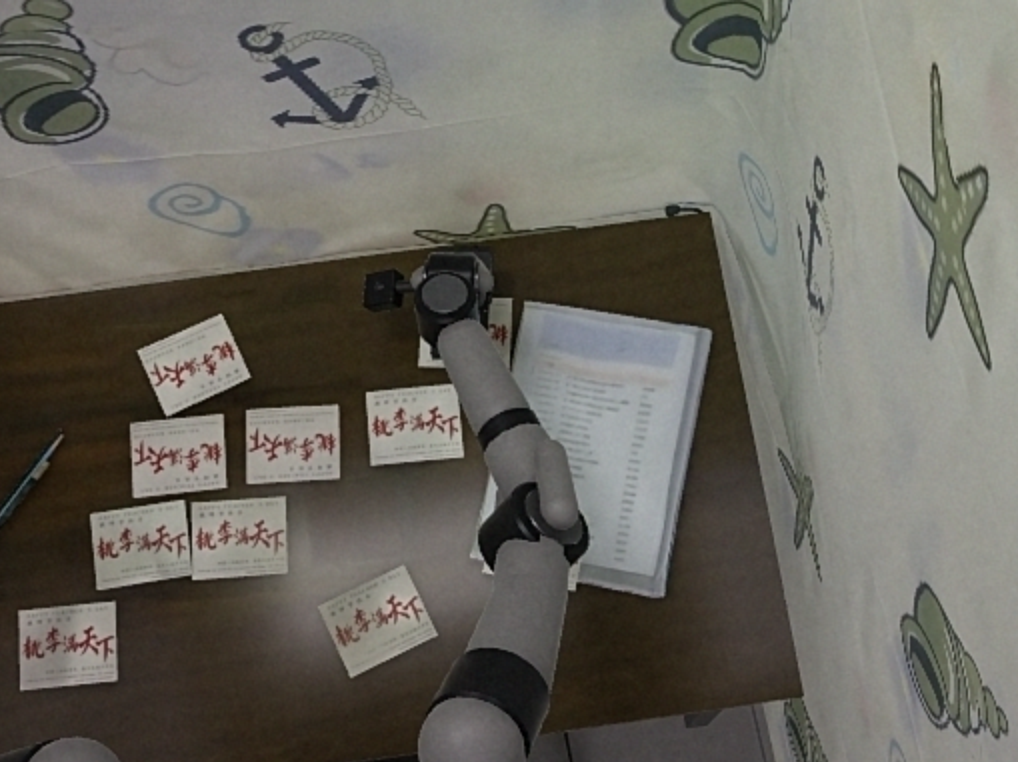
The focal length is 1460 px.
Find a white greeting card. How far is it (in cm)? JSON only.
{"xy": [237, 533], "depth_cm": 168.4}
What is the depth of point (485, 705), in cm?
113.6
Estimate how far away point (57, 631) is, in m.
1.65
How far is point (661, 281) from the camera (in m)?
1.77
